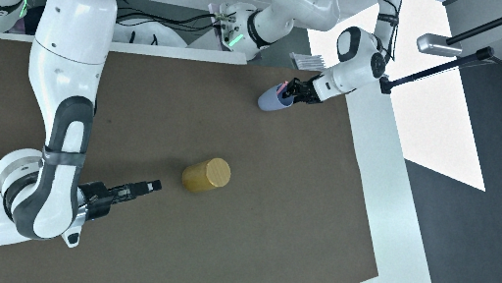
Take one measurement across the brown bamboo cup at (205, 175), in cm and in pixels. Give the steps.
Physical span ≈ 7.7 cm
Opposite edges: (202, 162), (209, 189)
Span in the image = √((209 - 202)² + (189 - 162)²) = 28 px
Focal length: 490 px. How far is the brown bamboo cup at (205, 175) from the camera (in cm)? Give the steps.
Depth = focal length × physical span / span in the image = 490 × 7.7 / 28 = 134.8 cm
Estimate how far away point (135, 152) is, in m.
1.35
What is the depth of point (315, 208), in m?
1.73
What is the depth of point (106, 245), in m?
1.25
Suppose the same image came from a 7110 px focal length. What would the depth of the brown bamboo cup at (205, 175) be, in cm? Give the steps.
Depth = focal length × physical span / span in the image = 7110 × 7.7 / 28 = 1955.2 cm
